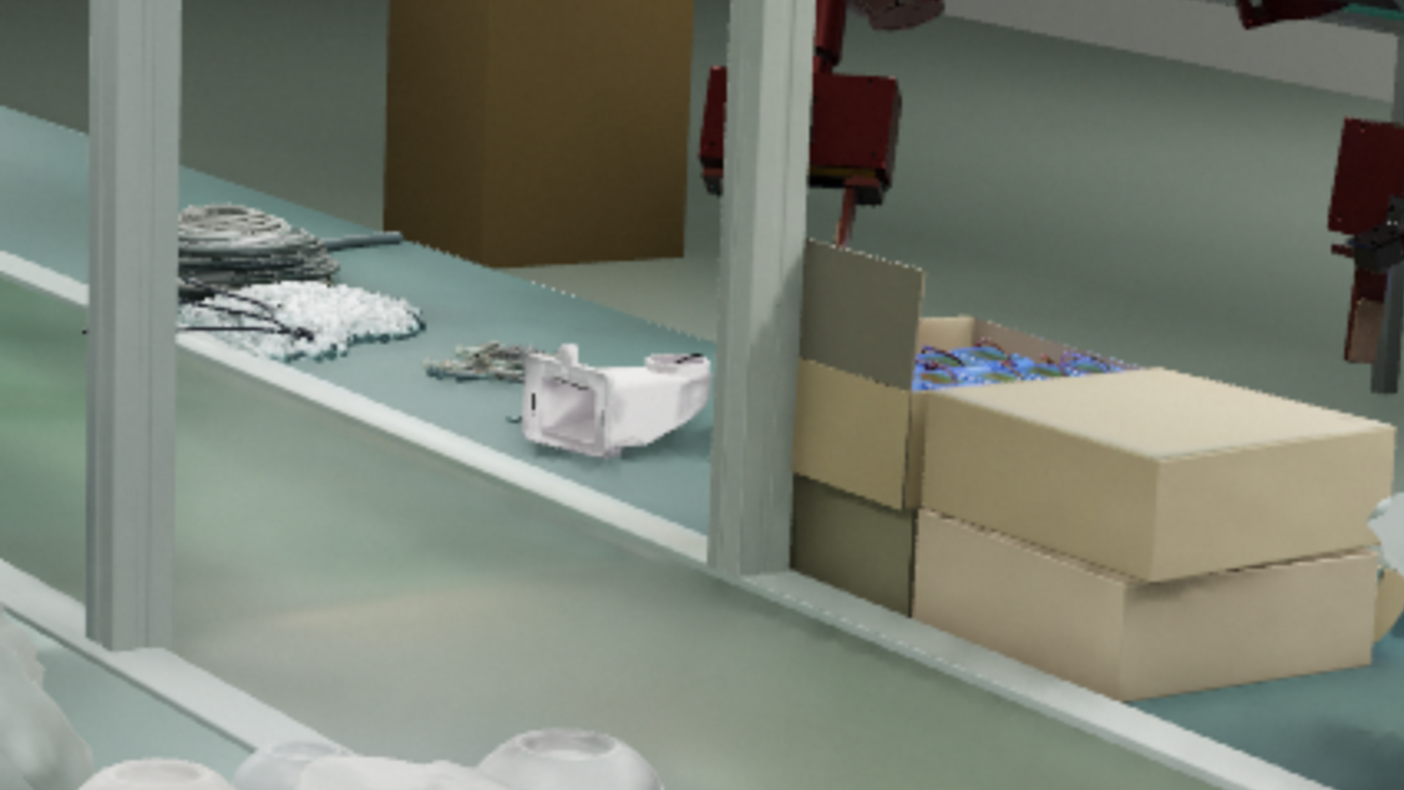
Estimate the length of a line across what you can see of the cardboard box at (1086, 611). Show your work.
True size ≈ 29.1 cm
Edges: (915, 596), (1380, 638)
Size in pixels = √((1380 - 915)² + (638 - 596)²) = 467 px
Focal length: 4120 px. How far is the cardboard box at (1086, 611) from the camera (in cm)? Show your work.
Distance = focal length · true size / size in pixels = 4120 · 29.1 / 467 = 256.7 cm
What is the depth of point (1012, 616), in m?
2.516
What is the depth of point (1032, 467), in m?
2.493
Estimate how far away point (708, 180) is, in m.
3.082
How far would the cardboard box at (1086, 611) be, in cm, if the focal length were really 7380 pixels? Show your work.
Distance = focal length · true size / size in pixels = 7380 · 29.1 / 467 = 459.9 cm
